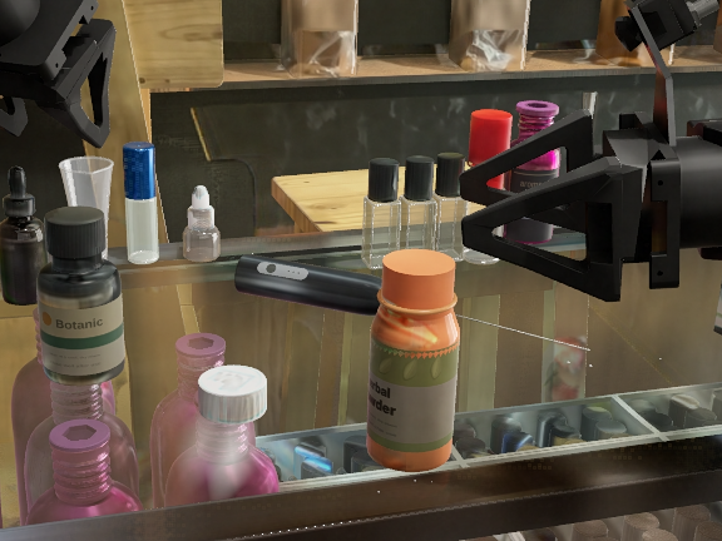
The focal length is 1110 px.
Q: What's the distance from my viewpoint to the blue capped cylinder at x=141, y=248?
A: 0.88 m.
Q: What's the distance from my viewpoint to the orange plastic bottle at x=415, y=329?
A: 0.59 m.
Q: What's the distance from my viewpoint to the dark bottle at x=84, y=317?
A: 0.68 m.
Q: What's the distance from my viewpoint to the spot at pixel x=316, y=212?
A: 1.20 m.
